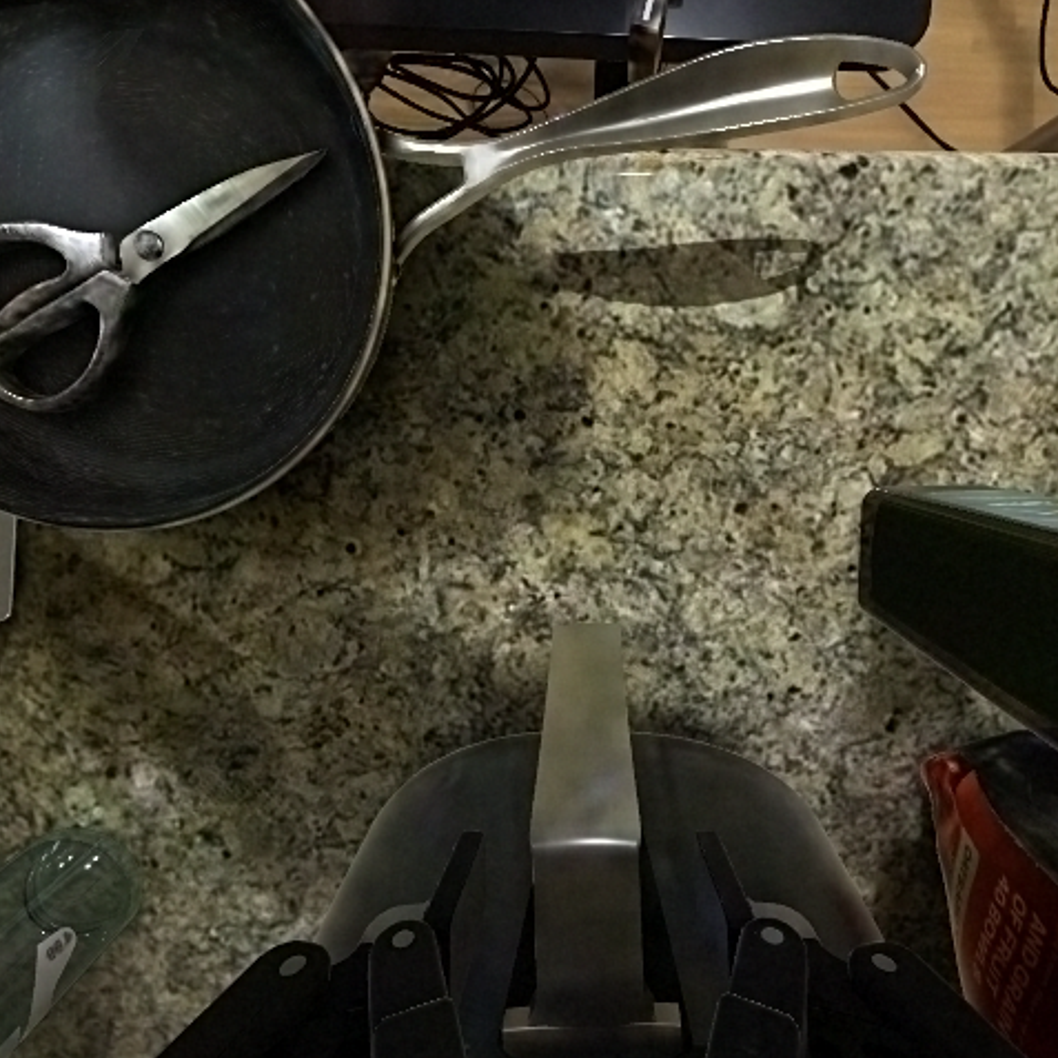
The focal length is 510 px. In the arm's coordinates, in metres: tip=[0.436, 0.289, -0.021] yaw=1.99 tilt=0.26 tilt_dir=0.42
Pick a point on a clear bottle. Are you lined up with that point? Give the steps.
Clear bottle: at (7, 979)
Where the gripper would land: (589, 816)
Offset right in the image ~ -0.273 m
Offset up in the image ~ -0.139 m
Image right, in the arm's axes = (cos(yaw), sin(yaw)) = (cos(1.99), sin(1.99)) = (-0.407, 0.913)
Image up, in the arm's axes = (-sin(yaw), cos(yaw)) = (-0.913, -0.407)
Move = offset right * image right + offset up * image up = -0.273 * (-0.407, 0.913) + (-0.139) * (-0.913, -0.407) = (0.238, -0.193) m
New position = tip + move = (0.436, 0.289) + (0.238, -0.193) = (0.674, 0.096) m
Distance to move = sqrt(0.238**2 + (-0.193)**2) = 0.306 m
Lined up (within 0.02 m)? 0.306 >= 0.02, so no
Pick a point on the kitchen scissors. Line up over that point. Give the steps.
Kitchen scissors: at (120, 262)
Where the gripper would land: (589, 816)
Offset right in the image ~ -0.239 m
Offset up in the image ~ 0.201 m
Image right, in the arm's axes = (cos(yaw), sin(yaw)) = (cos(1.99), sin(1.99)) = (-0.407, 0.913)
Image up, in the arm's axes = (-sin(yaw), cos(yaw)) = (-0.913, -0.407)
Move = offset right * image right + offset up * image up = -0.239 * (-0.407, 0.913) + 0.201 * (-0.913, -0.407) = (-0.086, -0.300) m
New position = tip + move = (0.436, 0.289) + (-0.086, -0.300) = (0.350, -0.011) m
Distance to move = sqrt((-0.086)**2 + (-0.300)**2) = 0.312 m
Lined up to begin with (within 0.02 m)? 0.312 >= 0.02, so no
